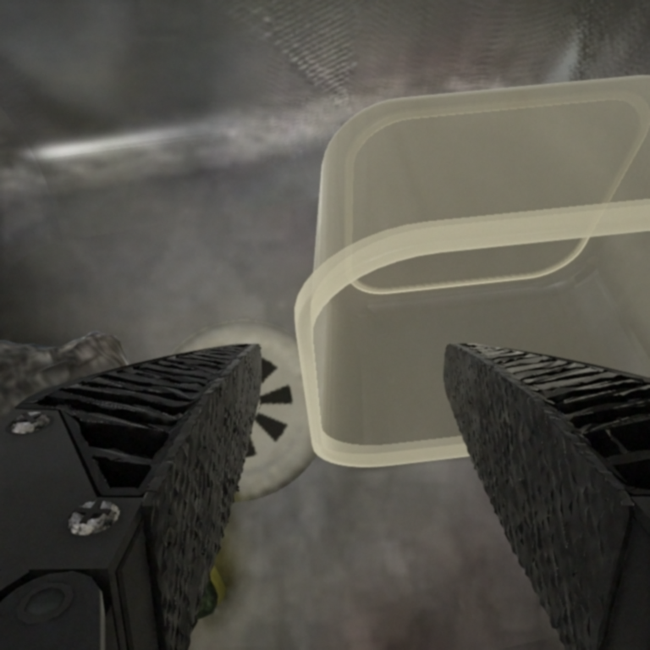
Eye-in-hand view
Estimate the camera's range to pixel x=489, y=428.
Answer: 9.4 cm
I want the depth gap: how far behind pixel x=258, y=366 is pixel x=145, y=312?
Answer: 12.8 cm
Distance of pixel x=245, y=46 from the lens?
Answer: 24.3 cm
